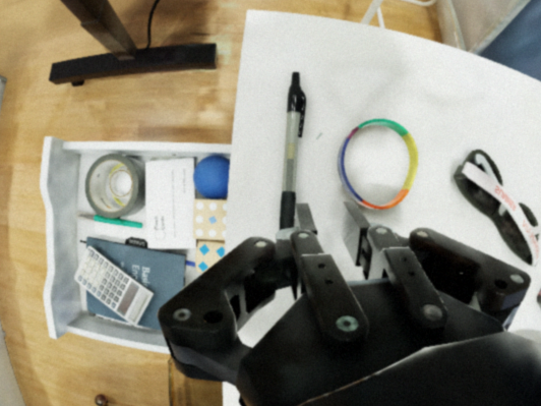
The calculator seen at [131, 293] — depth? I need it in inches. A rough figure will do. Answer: 16 inches
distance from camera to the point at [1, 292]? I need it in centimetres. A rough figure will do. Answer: 92 centimetres
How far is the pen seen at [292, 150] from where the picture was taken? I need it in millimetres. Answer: 202 millimetres
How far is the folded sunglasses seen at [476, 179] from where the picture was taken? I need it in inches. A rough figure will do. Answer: 8 inches
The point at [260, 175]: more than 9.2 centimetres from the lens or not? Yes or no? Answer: yes
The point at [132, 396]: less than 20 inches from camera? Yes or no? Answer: no
